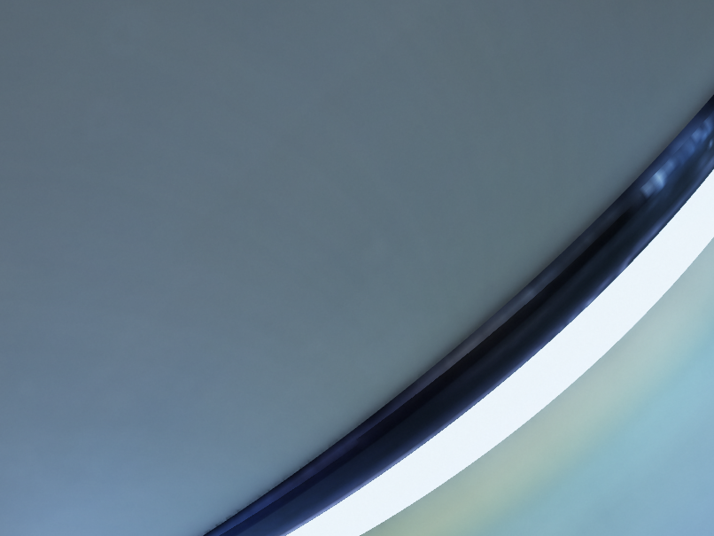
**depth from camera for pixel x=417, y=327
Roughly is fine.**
3 inches

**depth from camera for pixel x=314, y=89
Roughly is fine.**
2 inches

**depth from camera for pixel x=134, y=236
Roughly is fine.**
2 inches

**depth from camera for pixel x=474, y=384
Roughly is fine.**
3 inches

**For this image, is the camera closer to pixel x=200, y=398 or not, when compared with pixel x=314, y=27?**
No

